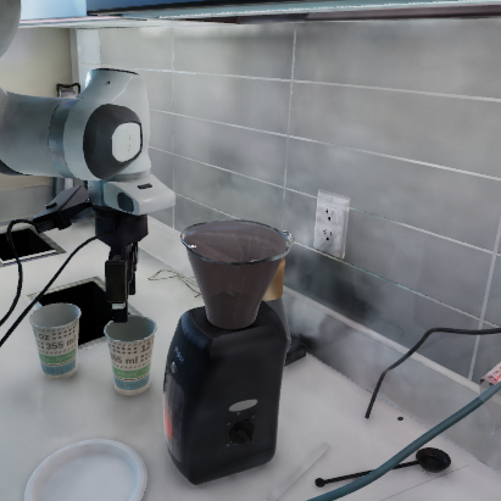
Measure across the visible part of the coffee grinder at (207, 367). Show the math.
Actual span: about 15.8 cm
Endpoints: (165, 363), (282, 376)
Span in the image = sqrt((282 - 165)^2 + (376 - 363)^2) = 118 px
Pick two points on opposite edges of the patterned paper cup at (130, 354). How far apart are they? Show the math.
Actual span: about 7.0 cm
Endpoints: (109, 354), (152, 354)
Span in the image = 152 - 109 = 43 px
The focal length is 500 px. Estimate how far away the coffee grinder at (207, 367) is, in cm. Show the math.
Distance = focal length * actual span / span in the image = 500 * 15.8 / 118 = 66.9 cm
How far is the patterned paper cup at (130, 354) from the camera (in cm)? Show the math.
Distance = focal length * actual span / span in the image = 500 * 7.0 / 43 = 81.4 cm
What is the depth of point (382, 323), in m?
0.861
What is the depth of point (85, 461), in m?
0.719
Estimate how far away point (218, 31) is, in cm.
107.3
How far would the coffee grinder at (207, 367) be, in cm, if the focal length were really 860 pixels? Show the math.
Distance = focal length * actual span / span in the image = 860 * 15.8 / 118 = 115.2 cm
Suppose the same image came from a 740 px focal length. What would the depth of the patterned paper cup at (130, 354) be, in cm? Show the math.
Distance = focal length * actual span / span in the image = 740 * 7.0 / 43 = 120.5 cm
